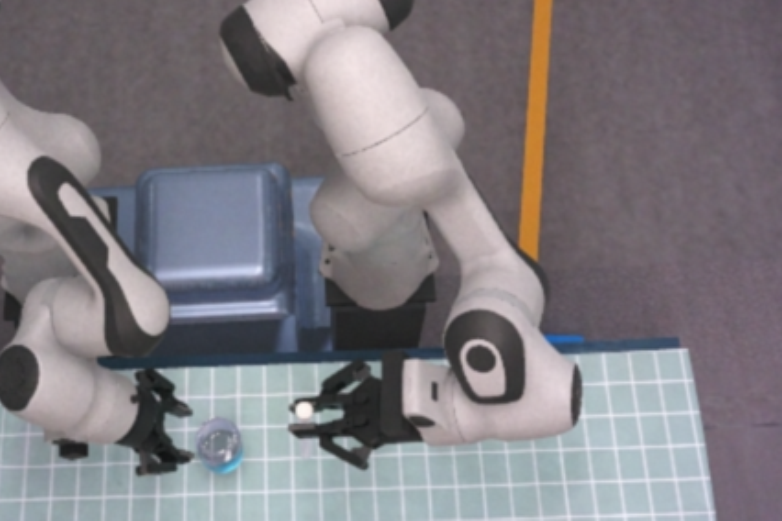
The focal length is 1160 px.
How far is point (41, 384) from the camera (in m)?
1.27
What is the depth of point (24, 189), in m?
1.23
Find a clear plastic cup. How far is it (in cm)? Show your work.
Location: (219, 433)
Edges: (219, 416), (219, 472)
Size in pixels = 472 − 416 = 56 px
True size ≈ 7.8 cm
Depth = focal length × true size ÷ size in pixels = 1160 × 7.8 ÷ 56 = 161.6 cm
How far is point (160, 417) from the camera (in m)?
1.49
